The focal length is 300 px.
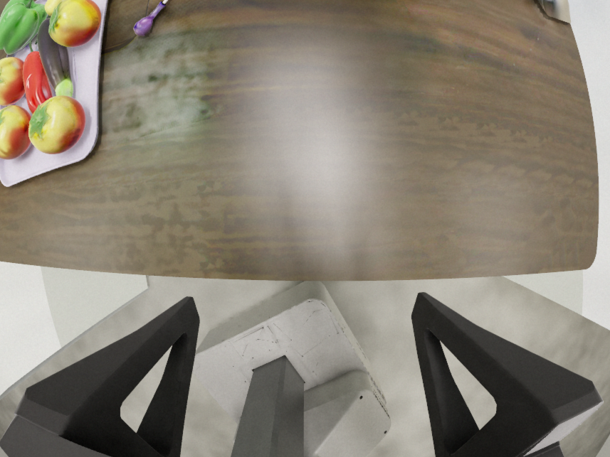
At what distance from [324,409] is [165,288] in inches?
29.08

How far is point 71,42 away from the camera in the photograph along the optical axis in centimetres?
23.2

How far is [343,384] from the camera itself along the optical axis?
0.793 meters

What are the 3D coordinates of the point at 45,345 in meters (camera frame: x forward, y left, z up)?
(0.482, 0.616, -0.269)

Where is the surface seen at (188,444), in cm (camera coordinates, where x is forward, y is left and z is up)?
(118.1, 61.1, -110.4)

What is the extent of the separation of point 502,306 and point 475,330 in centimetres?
132.2

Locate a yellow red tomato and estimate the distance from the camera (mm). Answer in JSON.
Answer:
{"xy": [69, 27], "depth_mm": 212}

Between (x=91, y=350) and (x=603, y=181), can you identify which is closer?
(x=603, y=181)

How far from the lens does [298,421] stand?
63.8 cm

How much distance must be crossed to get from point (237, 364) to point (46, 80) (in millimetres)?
857

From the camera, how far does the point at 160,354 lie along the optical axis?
81mm

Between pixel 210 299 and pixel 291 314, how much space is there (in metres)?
0.410

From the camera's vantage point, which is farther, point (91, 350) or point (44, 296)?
point (91, 350)

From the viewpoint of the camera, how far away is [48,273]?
532 millimetres

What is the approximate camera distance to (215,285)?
106.6 cm

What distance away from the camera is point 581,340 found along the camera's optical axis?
1.110 m

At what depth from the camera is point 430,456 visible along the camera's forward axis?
3.910 feet

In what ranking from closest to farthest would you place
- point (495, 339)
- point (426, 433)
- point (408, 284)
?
point (495, 339), point (408, 284), point (426, 433)
